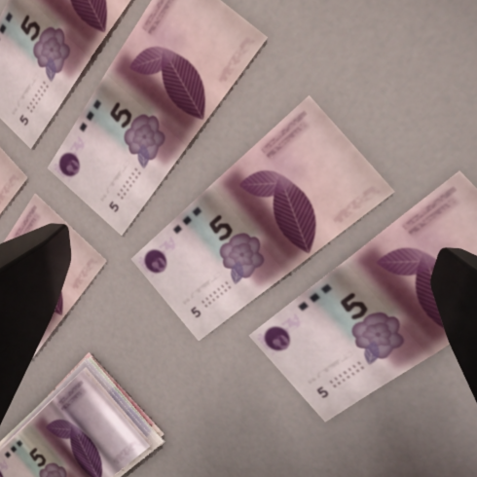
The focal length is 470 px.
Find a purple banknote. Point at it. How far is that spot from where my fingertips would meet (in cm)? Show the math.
Where the fingertips would meet: at (248, 255), depth ≈ 11.3 cm
Purple banknote: at (330, 339), depth ≈ 25.2 cm
Ahead = object depth - fingertip depth = 25.2 - 11.3 = 13.9 cm
Right of the fingertips ≈ 6.0 cm
Down from the fingertips ≈ 5.4 cm
Distance = sqrt(ahead^2 + right^2 + down^2) = sqrt(13.9^2 + 6.0^2 + 5.4^2) = 16.1 cm
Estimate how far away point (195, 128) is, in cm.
25.4
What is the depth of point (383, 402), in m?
0.251
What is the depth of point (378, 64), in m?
0.222
